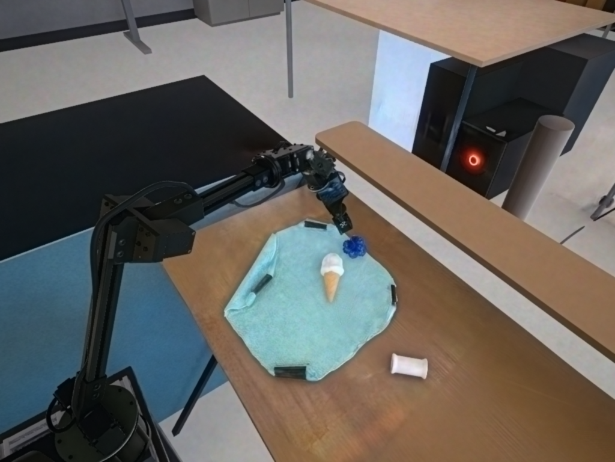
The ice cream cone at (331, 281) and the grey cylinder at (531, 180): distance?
122.1 cm.

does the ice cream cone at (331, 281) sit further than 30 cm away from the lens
Yes.

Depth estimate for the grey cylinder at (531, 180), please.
153.9 cm.

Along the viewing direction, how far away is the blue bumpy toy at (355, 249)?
75.8 cm.

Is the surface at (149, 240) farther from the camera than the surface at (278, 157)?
No.

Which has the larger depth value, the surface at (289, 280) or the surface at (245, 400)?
The surface at (289, 280).

